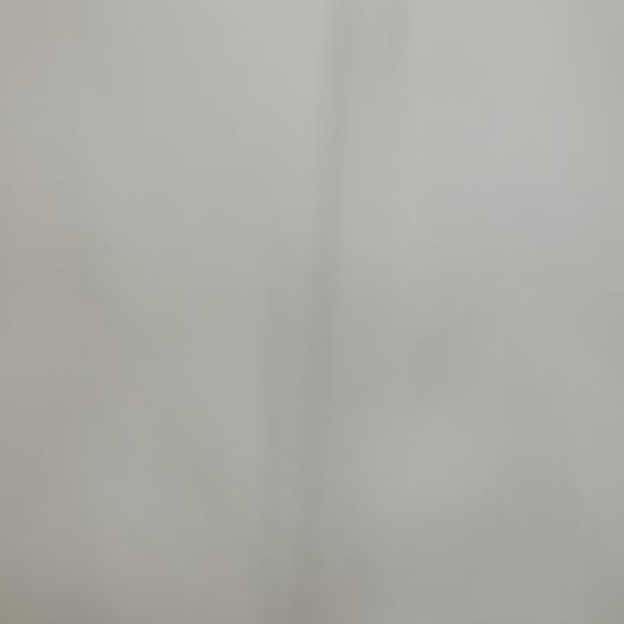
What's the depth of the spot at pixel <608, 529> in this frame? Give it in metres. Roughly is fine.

~2.1 m

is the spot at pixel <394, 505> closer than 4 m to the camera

Yes

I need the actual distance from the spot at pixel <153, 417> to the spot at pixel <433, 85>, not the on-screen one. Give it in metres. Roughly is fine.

~0.3 m

